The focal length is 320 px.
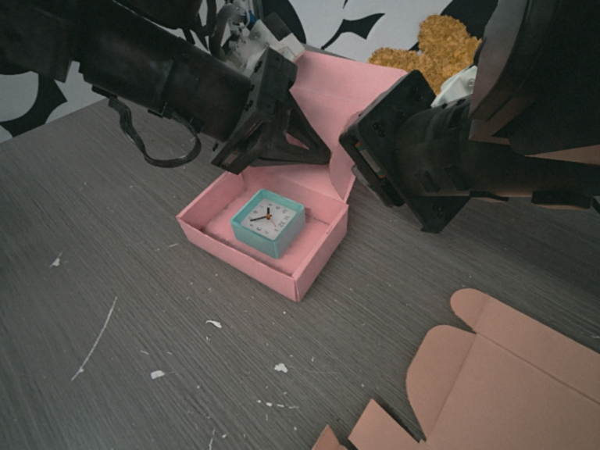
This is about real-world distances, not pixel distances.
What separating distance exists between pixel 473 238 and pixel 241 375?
27.4 cm

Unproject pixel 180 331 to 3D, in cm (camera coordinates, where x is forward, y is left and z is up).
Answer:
(29.6, 11.0, -9.9)

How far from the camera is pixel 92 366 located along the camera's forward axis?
28.0 centimetres

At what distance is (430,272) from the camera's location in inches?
12.71

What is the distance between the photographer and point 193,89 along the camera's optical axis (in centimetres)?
23.1

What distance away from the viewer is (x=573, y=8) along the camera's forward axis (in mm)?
69

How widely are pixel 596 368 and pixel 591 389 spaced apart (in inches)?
0.73

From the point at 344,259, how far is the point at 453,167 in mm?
184

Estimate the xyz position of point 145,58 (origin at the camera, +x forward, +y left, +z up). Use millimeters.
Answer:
(214, 104, 112)

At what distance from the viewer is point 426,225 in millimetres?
232

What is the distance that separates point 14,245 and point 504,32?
492 mm

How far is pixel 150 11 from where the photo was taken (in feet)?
0.641

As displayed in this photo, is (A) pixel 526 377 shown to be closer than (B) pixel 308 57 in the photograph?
Yes

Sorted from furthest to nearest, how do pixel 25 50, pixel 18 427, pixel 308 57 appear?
1. pixel 308 57
2. pixel 18 427
3. pixel 25 50

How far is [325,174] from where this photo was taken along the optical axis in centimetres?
34.3

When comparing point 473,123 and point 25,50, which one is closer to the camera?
point 473,123

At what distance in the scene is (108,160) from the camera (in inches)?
18.60
